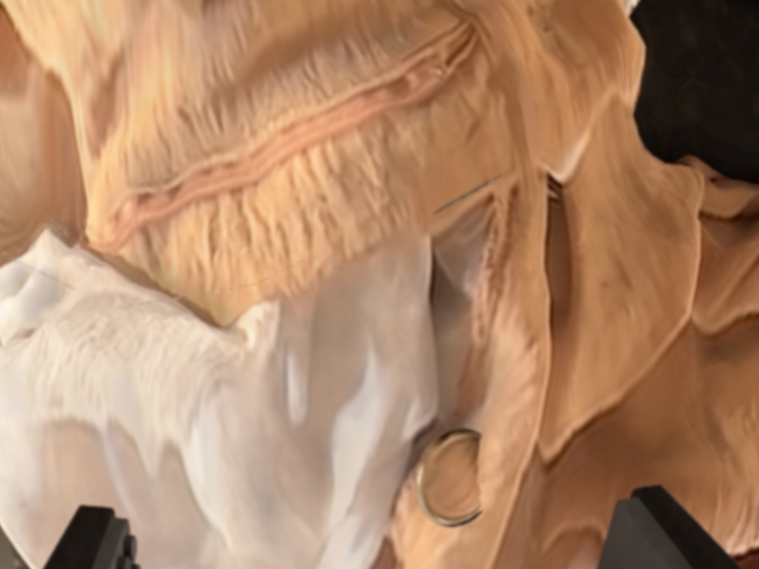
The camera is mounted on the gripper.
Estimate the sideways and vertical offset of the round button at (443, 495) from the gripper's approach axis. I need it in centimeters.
Right: 2.1 centimeters and down: 2.4 centimeters

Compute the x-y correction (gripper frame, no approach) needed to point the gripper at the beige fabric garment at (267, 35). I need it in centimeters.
Left: 1.6 centimeters and up: 7.1 centimeters

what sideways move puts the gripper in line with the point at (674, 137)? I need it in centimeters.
Right: 11.6 centimeters

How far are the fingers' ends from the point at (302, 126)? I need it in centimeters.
~8.8 centimeters

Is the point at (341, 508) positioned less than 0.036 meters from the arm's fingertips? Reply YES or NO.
NO

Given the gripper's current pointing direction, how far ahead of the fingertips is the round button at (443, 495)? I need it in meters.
~0.044 meters

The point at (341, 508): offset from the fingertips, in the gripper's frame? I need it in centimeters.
Right: 0.1 centimeters, down: 3.7 centimeters and forward: 6.0 centimeters

